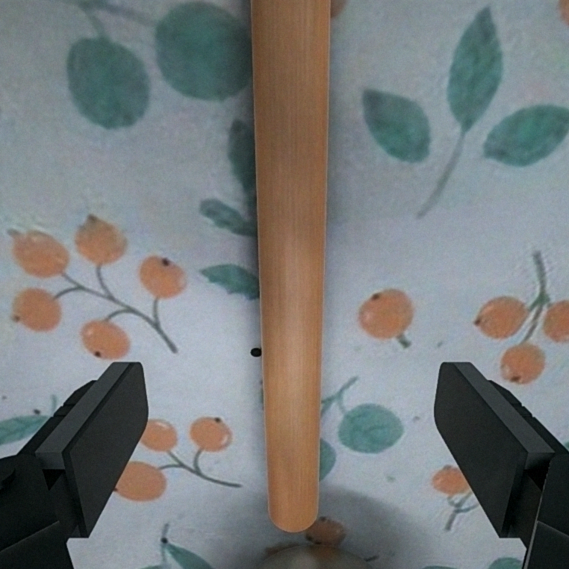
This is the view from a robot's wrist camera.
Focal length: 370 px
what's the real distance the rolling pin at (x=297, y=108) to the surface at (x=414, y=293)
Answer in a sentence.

That's roughly 3.7 inches.

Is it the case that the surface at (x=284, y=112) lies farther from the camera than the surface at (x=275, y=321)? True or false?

false

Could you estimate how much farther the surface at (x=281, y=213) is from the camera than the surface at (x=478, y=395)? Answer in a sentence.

It's 1.7 inches deeper.

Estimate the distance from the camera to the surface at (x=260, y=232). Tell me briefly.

Close to 5.5 inches.

